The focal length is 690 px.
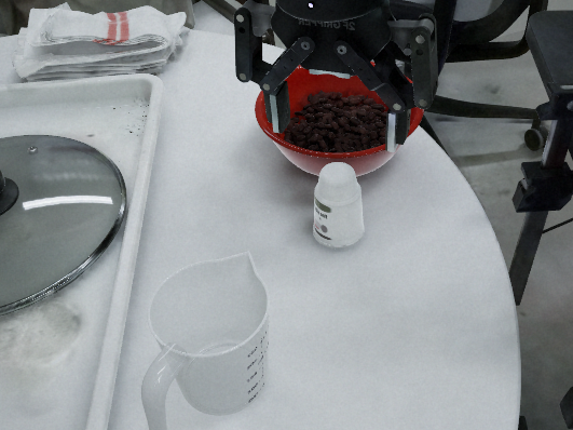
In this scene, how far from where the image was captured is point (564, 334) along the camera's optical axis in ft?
4.671

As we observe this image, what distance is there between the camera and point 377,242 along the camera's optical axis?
611 mm

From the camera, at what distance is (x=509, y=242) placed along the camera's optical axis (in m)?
1.618

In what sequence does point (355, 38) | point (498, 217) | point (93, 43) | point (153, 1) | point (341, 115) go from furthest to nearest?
point (498, 217) > point (153, 1) > point (93, 43) > point (341, 115) > point (355, 38)

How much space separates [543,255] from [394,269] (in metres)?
1.114

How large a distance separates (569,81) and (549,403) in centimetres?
88.4

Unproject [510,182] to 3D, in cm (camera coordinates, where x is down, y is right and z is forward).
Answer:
(-8.5, 57.7, 176.8)

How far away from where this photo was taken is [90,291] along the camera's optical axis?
23.06 inches

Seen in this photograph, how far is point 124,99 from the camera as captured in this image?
0.784 m

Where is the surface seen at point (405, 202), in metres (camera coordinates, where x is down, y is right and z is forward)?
(-0.012, 0.111, 0.646)

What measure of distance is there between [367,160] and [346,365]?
0.197 meters

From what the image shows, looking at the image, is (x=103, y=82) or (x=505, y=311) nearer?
(x=505, y=311)

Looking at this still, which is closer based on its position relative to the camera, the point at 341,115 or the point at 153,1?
the point at 341,115

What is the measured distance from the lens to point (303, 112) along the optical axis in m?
0.727

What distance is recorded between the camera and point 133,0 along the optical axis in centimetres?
117.4

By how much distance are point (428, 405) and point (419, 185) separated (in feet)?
0.779

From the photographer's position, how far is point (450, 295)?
1.847ft

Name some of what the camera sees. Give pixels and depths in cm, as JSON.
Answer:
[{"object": "white towel", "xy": [153, 26], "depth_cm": 83.2}, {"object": "clear measuring cup", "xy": [236, 313], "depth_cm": 52.3}, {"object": "white bottle", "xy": [328, 217], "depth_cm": 58.7}]
